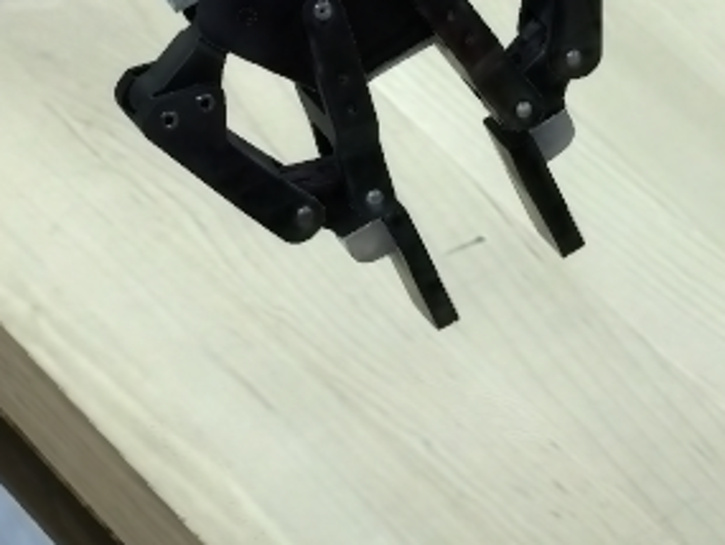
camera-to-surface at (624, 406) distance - 169 cm
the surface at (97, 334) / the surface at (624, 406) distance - 16 cm
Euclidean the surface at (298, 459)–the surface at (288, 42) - 18 cm
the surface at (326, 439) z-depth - 168 cm
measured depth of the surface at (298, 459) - 167 cm
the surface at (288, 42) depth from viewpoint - 153 cm
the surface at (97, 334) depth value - 172 cm
